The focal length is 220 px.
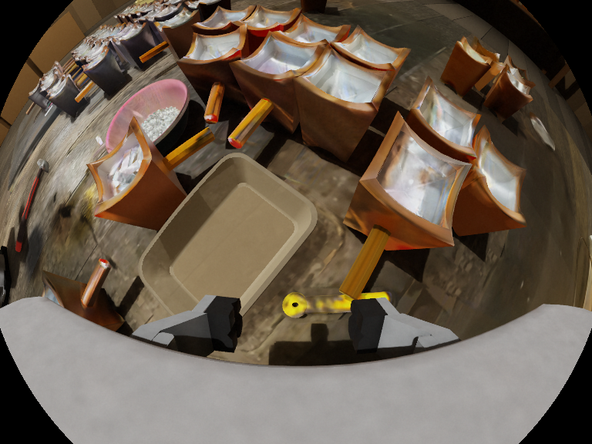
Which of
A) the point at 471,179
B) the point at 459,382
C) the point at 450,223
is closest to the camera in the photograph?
the point at 459,382

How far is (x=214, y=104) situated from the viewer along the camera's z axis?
24.6 centimetres

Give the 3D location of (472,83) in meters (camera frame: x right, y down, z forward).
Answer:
(0.394, -0.310, 0.299)

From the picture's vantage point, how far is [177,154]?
23.3cm

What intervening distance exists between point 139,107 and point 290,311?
450 mm

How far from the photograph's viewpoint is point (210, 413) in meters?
0.022

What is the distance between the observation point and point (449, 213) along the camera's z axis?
0.155 meters

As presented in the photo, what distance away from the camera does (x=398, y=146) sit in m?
0.189

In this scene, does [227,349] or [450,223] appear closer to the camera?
[227,349]

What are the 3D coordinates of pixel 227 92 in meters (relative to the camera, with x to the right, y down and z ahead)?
(-0.107, -0.203, 0.287)

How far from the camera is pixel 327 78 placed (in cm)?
22.4

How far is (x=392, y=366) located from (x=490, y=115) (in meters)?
0.651

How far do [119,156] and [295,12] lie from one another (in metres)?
0.353

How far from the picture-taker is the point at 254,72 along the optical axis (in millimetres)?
211

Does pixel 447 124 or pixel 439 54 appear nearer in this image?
pixel 447 124

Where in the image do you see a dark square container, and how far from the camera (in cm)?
(138, 42), 31.5 cm

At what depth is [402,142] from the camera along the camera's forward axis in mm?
183

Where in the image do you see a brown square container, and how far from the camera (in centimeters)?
(341, 112), 20.1 centimeters

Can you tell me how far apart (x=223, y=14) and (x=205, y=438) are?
1.731 feet

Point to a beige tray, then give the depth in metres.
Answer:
[237, 238], 0.268 metres
